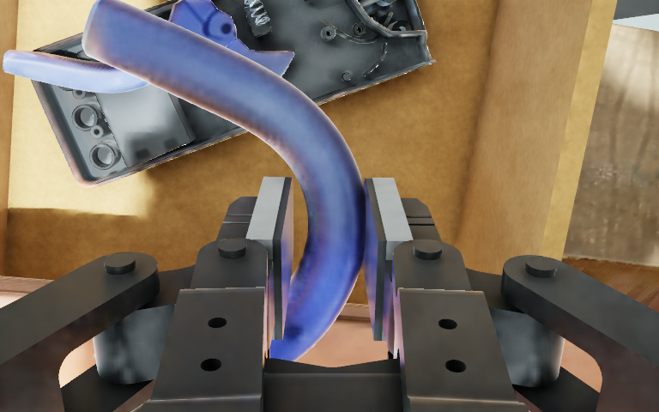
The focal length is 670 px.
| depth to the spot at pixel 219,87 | 144 millimetres |
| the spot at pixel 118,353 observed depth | 110 millimetres |
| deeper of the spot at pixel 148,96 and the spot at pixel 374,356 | The spot at pixel 148,96 |
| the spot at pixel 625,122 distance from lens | 394 millimetres |
